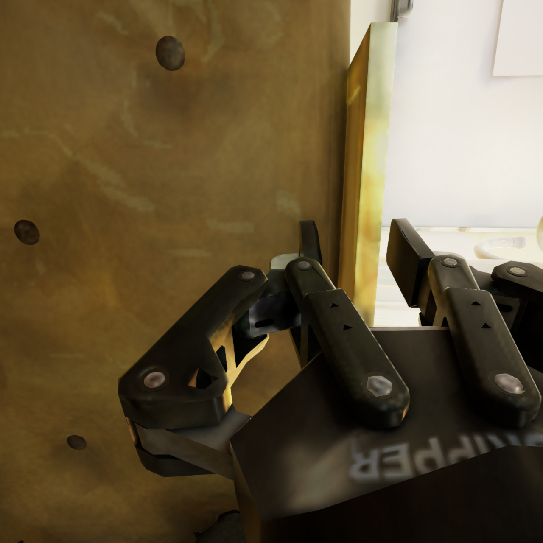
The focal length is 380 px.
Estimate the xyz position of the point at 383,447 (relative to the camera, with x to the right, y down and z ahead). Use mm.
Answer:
(21, 32, 70)

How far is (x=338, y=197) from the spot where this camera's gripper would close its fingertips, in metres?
0.048

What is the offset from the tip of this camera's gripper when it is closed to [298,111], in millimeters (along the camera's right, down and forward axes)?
(-22, -62, 13)

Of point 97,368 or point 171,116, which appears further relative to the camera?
point 97,368

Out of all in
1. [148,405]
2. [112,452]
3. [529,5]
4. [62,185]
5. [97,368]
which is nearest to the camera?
[148,405]

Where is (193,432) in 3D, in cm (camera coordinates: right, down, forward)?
(-1.7, 3.5, 8.1)

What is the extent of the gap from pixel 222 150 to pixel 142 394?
0.138 m

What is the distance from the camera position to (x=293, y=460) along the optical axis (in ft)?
0.225

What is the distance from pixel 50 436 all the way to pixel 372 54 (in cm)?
31.9

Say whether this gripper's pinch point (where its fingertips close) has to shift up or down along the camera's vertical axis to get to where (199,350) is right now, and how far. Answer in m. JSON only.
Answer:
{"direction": "down", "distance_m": 0.033}

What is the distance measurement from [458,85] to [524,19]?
0.232m

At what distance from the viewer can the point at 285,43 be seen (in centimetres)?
17.4

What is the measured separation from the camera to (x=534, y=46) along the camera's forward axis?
114.3cm

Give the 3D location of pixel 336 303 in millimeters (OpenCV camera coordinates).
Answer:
(17, 8, 98)

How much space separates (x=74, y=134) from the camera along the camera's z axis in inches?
7.56

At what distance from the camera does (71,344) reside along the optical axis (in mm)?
233

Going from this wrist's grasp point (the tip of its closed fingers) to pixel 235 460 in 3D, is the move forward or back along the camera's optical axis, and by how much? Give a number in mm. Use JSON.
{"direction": "back", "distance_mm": 94}

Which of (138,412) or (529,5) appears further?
(529,5)

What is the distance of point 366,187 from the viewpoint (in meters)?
0.168

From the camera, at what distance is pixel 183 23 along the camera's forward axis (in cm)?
18.0

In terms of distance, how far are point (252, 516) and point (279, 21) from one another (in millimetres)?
187

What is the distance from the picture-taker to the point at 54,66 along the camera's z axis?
0.180 m

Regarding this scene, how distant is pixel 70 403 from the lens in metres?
0.252

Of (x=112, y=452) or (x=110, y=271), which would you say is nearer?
(x=110, y=271)

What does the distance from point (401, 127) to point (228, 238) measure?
1.251 metres

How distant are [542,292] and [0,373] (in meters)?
0.293

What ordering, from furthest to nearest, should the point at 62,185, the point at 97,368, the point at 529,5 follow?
the point at 529,5 > the point at 97,368 > the point at 62,185
